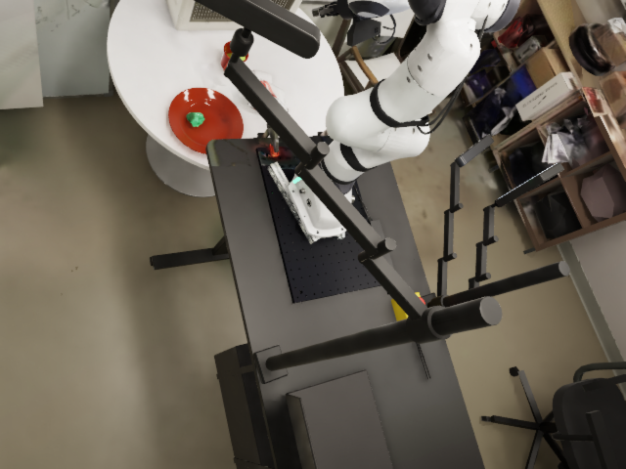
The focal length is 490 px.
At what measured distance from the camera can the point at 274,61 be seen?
6.392 ft

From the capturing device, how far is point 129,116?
2.409 metres

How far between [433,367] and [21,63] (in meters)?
1.908

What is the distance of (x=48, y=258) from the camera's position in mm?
2052

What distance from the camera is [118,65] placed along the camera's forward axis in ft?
5.446

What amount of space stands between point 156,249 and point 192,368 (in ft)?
1.852

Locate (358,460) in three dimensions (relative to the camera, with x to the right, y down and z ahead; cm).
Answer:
(11.5, 57.2, 123.6)

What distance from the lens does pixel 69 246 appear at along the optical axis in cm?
210.2

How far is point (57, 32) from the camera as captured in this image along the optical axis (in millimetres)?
1984

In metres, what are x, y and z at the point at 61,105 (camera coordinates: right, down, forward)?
(-1.175, -0.605, 2.285)

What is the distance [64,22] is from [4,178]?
27.40 inches

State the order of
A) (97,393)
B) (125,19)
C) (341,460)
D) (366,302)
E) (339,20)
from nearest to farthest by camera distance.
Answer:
(341,460) < (366,302) < (125,19) < (97,393) < (339,20)

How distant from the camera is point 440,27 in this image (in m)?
0.869

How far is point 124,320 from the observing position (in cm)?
209.8

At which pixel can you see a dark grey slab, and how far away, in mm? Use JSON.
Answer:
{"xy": [340, 414], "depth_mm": 1254}

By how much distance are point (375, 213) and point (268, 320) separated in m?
0.496

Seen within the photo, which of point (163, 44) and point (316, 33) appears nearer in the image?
point (316, 33)

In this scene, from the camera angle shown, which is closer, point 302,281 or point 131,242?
point 302,281
